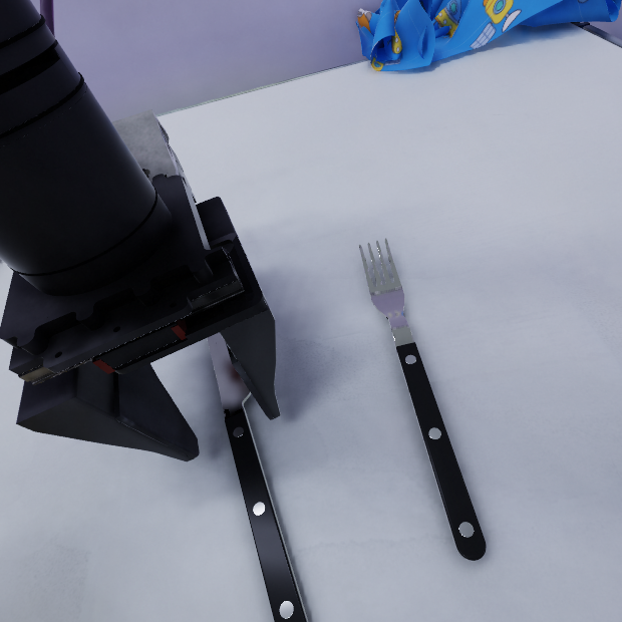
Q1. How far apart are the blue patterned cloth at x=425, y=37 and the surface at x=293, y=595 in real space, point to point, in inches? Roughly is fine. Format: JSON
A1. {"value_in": 24}

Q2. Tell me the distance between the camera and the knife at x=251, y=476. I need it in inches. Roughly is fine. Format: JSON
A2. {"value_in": 7}

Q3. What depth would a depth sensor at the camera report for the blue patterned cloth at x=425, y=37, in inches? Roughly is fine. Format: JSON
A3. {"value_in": 19}

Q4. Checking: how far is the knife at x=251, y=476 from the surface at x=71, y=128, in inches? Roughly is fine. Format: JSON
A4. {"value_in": 6}

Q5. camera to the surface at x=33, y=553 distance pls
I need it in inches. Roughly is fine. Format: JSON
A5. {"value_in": 8}

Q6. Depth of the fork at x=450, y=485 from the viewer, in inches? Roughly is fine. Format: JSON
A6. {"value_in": 6}

